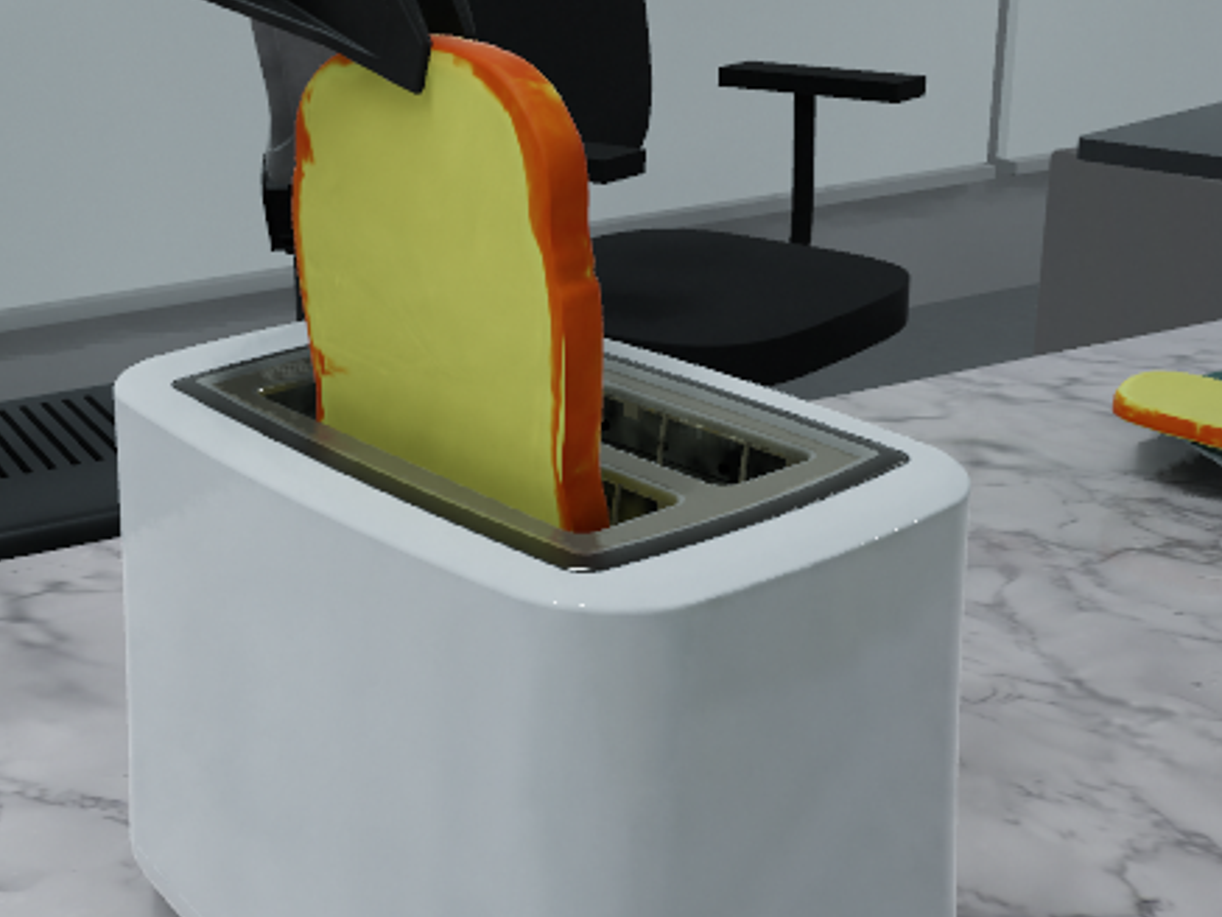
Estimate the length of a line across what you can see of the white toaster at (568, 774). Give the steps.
Physical size: about 22.1 cm
Endpoints: (129, 765), (955, 783)
Size in the image = sqrt((955 - 129)^2 + (783 - 765)^2) = 826 px
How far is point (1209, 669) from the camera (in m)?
0.669
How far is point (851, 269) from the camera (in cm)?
222.2
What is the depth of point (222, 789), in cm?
47.0
